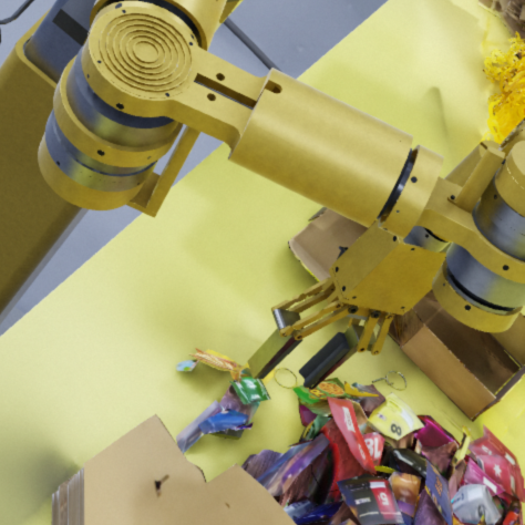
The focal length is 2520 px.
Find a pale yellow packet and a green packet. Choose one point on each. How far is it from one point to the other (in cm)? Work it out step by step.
Pale yellow packet: at (400, 415), depth ≈ 253.4 cm
Green packet: at (253, 391), depth ≈ 251.5 cm
Offset in the image plane ≈ 15.1 cm
Depth offset = 253.4 − 251.5 = 1.9 cm
Total distance = √(offset in the image plane² + depth offset²) = √(15.1² + 1.9²) = 15.2 cm
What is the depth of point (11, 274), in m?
2.847
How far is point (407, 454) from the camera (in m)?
2.519
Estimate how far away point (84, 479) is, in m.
2.287
